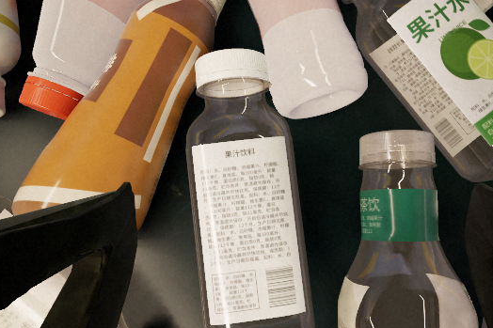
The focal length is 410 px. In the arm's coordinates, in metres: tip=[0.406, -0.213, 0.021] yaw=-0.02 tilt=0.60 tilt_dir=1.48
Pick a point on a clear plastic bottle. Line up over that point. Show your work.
Clear plastic bottle: at (254, 147)
Going straight down, the gripper lands at: (284, 219)
Offset right in the picture: about -0.015 m
Offset up in the picture: about 0.035 m
Picture right, in the arm's axes = (cos(yaw), sin(yaw)) = (cos(-0.02), sin(-0.02)) = (1.000, -0.020)
Picture up, in the arm's axes = (-sin(yaw), cos(yaw)) = (0.020, 1.000)
Move = offset right * picture right + offset up * picture up = -0.015 * (1.000, -0.020) + 0.035 * (0.020, 1.000) = (-0.014, 0.035) m
New position = tip + move = (0.406, -0.213) + (-0.014, 0.035) = (0.392, -0.178) m
Distance to move = sqrt((-0.014)^2 + 0.035^2) = 0.038 m
Lined up to begin with (within 0.02 m)? 0.038 >= 0.02, so no
